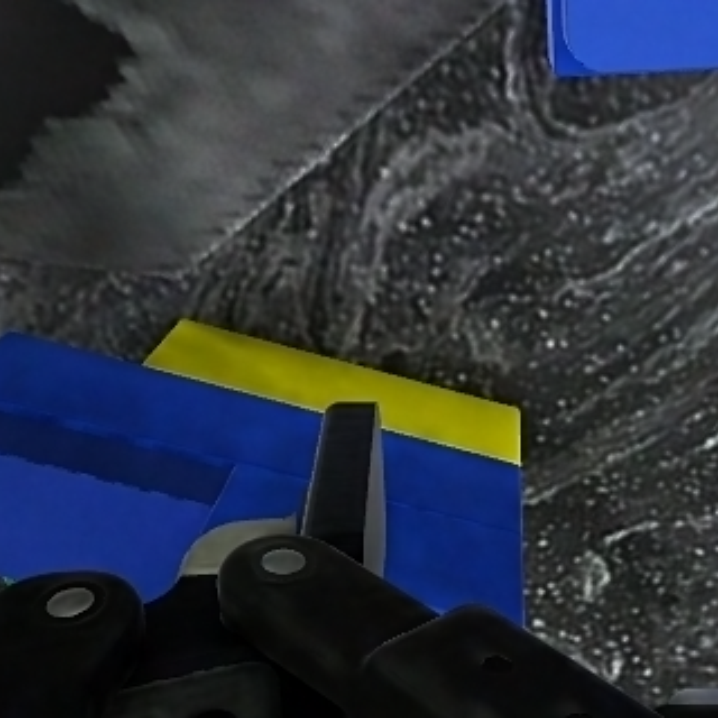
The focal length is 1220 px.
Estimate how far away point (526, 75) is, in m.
0.304
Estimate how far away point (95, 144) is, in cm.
31.0
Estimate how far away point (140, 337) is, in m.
0.326
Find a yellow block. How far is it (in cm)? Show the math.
Position in the image: (308, 384)
Edges: (161, 341), (520, 437)
Span in pixels = √((520 − 161)² + (437 − 341)²) = 372 px
Physical span ≈ 9.3 cm
Distance from the camera = focal length × physical span ÷ span in pixels = 1220 × 9.3 ÷ 372 = 30.5 cm
